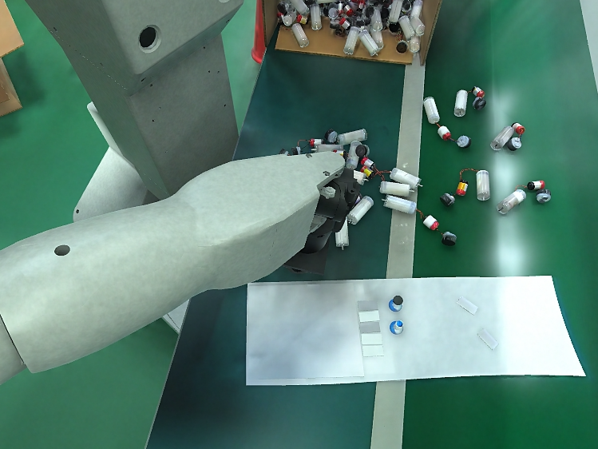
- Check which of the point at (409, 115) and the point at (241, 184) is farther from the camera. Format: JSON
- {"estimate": "point at (409, 115)"}
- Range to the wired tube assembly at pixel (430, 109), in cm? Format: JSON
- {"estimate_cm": 83.3}
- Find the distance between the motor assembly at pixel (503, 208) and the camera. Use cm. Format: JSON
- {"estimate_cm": 74.1}
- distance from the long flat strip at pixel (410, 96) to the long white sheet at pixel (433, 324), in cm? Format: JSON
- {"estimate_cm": 46.1}
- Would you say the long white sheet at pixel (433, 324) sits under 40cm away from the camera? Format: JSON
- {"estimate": false}
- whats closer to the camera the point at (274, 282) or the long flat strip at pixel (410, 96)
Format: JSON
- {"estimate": "point at (274, 282)"}
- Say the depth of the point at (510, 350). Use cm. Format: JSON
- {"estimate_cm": 63.8}
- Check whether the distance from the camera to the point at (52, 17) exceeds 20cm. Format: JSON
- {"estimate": true}
